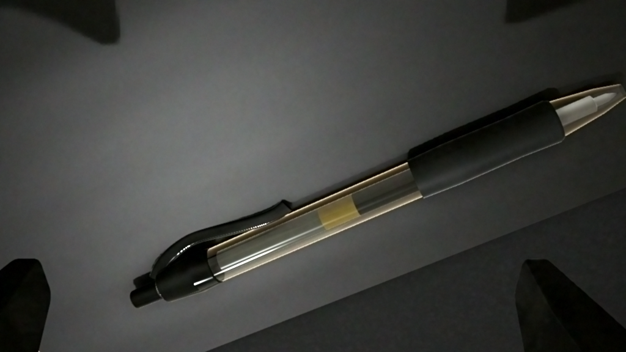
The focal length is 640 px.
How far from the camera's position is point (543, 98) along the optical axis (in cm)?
16.2

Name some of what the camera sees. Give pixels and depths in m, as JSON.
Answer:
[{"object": "pen", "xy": [521, 133], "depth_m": 0.158}]

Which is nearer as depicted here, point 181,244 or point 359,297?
point 181,244

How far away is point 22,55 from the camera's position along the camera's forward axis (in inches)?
5.82

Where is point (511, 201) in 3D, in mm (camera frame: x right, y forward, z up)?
(56, 179, -7)

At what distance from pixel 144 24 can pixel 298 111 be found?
0.136 feet

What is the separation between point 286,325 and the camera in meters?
0.22

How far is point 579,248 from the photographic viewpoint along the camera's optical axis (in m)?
0.21

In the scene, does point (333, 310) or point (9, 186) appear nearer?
point (9, 186)

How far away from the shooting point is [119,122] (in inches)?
6.22

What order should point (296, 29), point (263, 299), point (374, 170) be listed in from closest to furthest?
point (296, 29)
point (374, 170)
point (263, 299)

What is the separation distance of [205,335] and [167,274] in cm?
3.2

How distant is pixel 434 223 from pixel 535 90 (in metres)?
0.05

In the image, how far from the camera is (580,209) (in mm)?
202

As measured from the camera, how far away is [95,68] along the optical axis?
0.15 meters

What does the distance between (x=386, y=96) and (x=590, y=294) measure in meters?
0.12

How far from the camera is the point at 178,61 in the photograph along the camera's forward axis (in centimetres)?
15.0

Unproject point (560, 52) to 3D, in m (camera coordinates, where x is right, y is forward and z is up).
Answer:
(0.060, 0.155, 0.030)
